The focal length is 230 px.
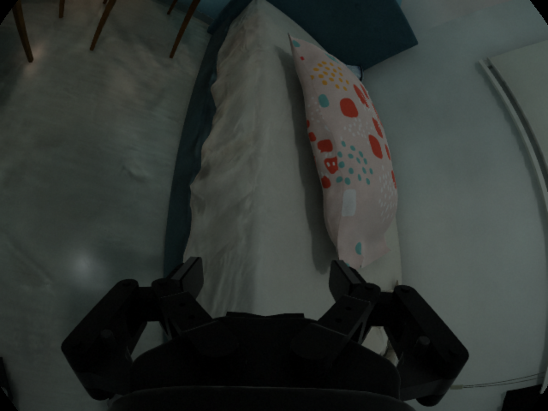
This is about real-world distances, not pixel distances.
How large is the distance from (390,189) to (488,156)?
74.1 cm

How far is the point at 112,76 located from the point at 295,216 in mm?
852

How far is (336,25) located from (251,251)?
1.29 meters

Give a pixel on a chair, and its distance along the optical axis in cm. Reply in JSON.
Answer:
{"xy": [190, 9], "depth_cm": 59.6}

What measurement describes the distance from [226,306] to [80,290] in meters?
0.47

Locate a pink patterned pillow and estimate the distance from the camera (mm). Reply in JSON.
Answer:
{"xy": [367, 178], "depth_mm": 453}

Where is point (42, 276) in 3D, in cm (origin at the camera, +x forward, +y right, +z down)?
(36.2, -63.4, 19.6)

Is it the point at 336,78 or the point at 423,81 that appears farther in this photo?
the point at 423,81

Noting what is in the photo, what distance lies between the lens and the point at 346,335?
60 mm

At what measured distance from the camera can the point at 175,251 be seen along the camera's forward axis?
55.4 cm

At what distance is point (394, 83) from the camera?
1.13m

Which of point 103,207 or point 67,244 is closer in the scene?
point 67,244

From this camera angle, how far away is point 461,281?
72.6cm

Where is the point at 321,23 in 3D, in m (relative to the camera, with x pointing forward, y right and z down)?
(0.950, 0.263, -1.007)

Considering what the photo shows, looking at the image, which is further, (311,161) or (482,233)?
(482,233)

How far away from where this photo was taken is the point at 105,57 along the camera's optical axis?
1.929ft

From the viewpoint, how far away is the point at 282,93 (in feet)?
1.79

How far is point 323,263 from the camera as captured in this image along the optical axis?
0.49m

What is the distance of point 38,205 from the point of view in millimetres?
393
